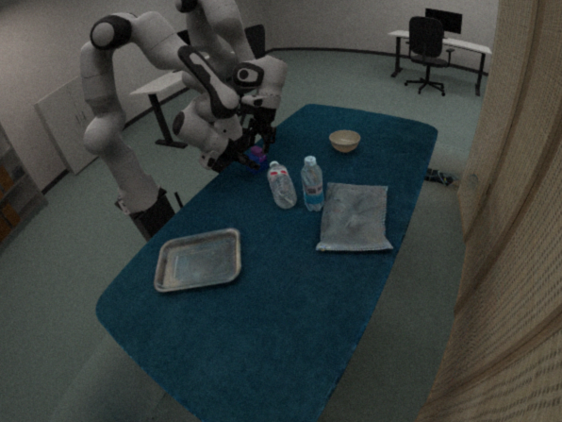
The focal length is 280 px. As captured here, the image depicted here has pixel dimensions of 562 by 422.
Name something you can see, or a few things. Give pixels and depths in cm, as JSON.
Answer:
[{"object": "silver metal tray", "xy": [181, 258], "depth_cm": 77.4}, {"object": "small clear water bottle", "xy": [317, 199], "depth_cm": 78.6}, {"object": "large clear bottle", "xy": [288, 193], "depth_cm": 81.0}, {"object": "grey bag", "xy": [343, 211], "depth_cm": 76.5}, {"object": "cream bowl", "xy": [343, 137], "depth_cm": 107.9}]

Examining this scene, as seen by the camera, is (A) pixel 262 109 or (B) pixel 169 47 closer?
(B) pixel 169 47

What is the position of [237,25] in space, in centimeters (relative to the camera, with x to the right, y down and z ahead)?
(-16.2, -63.0, 80.5)

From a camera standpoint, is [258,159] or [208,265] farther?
[258,159]

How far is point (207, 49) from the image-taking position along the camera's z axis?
3.207 feet

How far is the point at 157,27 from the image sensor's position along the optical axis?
2.011ft

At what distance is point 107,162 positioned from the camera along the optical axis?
0.830 metres

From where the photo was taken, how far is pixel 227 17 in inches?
30.14

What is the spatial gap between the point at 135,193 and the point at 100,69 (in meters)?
0.455

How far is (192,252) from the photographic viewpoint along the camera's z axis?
0.783m

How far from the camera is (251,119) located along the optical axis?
992mm

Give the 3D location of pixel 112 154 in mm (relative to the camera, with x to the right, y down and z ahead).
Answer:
(-553, -193, 799)

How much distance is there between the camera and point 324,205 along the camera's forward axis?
2.666ft

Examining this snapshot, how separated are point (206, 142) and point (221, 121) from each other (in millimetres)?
409

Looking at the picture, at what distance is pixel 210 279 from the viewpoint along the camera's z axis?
27.62 inches

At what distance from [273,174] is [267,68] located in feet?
1.159

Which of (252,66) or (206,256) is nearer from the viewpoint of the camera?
(206,256)

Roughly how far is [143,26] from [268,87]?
0.443 m
